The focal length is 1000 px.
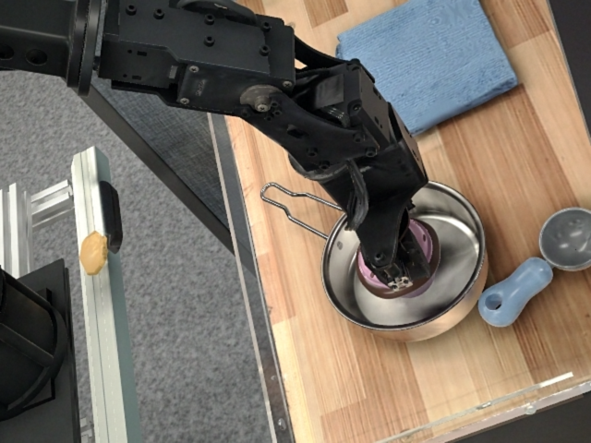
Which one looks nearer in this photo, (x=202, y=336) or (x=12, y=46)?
(x=12, y=46)

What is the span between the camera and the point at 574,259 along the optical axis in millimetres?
559

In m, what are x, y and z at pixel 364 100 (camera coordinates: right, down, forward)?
(0.031, -0.054, 0.446)

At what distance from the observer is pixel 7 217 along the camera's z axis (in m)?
0.778

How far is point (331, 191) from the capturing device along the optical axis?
1.620 feet

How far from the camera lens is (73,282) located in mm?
1544

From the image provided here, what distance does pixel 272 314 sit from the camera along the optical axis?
0.628 m

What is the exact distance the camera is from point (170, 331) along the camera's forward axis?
55.93 inches

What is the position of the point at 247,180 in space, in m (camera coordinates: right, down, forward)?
(-0.034, -0.029, 0.692)

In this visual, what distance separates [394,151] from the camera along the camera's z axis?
479 mm

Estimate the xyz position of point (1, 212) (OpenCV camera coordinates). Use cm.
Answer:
(-22.9, -0.7, 77.5)

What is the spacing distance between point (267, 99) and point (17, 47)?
0.344 ft

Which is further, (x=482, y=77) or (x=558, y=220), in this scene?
(x=482, y=77)

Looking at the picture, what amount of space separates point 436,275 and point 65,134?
49.01 inches

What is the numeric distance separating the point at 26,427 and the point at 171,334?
767 millimetres

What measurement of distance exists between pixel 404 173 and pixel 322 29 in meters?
0.271

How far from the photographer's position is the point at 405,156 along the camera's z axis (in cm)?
48.3

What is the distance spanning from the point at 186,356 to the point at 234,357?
0.077 meters

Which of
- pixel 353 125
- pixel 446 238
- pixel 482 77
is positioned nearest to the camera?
pixel 353 125

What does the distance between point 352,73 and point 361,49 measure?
0.828ft

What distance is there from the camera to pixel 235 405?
4.318 ft

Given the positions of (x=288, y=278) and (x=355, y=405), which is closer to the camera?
(x=355, y=405)

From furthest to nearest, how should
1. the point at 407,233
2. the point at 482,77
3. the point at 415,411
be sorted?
the point at 482,77, the point at 415,411, the point at 407,233
